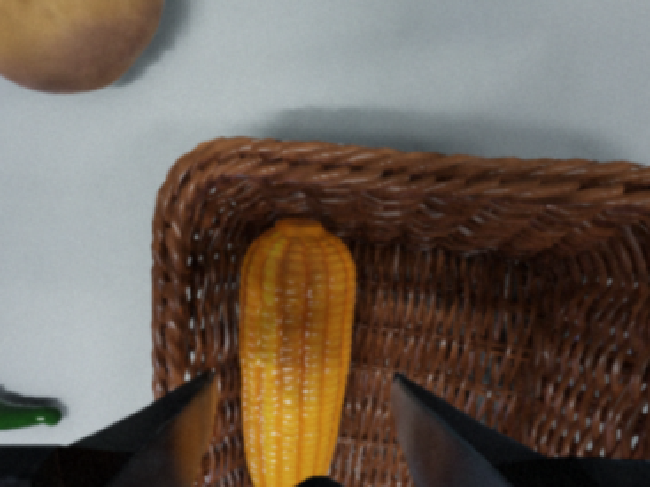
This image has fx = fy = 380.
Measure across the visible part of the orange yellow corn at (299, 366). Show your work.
Real span ≈ 4.4 cm
Edges: (240, 366), (348, 366)
Span in the image = 348 − 240 = 108 px
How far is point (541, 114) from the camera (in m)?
0.168
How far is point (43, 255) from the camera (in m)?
0.225
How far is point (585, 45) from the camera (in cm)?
16.0
